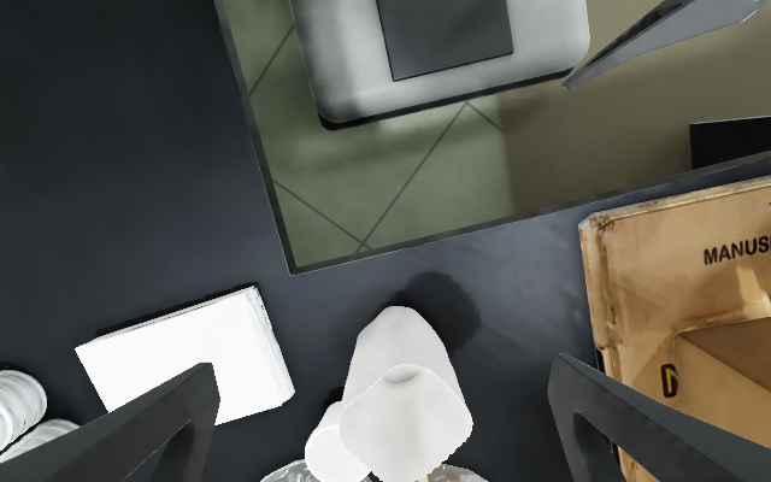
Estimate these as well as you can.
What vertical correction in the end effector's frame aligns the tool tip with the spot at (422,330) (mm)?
The gripper should go 105 mm down.
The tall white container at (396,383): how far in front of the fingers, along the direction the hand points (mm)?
185 mm forward.
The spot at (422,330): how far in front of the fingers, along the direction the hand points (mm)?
166 mm forward.
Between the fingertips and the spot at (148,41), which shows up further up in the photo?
The spot at (148,41) is further up in the photo.
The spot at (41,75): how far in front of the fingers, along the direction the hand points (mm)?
237 mm forward.
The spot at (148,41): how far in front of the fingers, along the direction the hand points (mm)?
242 mm forward.
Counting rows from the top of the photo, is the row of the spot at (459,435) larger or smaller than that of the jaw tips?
The row number is larger for the spot at (459,435).
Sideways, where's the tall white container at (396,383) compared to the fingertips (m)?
It comes to 0.012 m right.
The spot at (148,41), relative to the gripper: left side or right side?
From what I can see, left.
